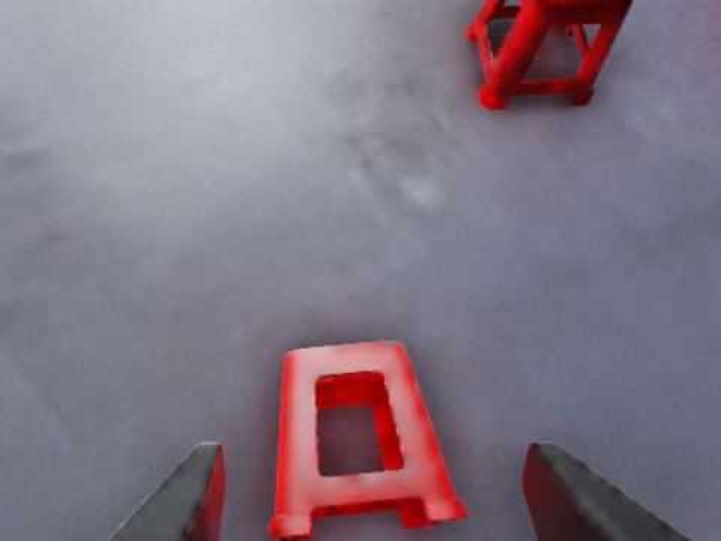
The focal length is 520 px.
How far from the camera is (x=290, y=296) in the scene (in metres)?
0.153

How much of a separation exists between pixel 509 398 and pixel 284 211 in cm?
8.6

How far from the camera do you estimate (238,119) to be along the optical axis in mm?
174

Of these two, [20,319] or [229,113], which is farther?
[229,113]

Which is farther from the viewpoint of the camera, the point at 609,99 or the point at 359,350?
the point at 609,99

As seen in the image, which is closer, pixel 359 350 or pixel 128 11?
pixel 359 350

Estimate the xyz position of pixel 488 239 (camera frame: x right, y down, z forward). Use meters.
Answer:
(0.039, -0.009, 0.165)

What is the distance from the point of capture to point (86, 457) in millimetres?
132

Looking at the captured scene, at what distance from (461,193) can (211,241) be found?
81mm

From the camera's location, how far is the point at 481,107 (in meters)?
0.183

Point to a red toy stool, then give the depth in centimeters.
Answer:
[340, 380], 14.0 centimeters

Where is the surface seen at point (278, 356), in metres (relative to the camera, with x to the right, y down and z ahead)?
(-0.023, 0.025, 0.146)

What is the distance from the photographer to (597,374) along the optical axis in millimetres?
152

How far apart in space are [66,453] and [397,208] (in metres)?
0.118

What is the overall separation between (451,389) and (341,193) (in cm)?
6.9

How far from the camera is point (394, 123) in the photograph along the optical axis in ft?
0.584

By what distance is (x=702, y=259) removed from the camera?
0.168 metres

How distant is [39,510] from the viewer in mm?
126
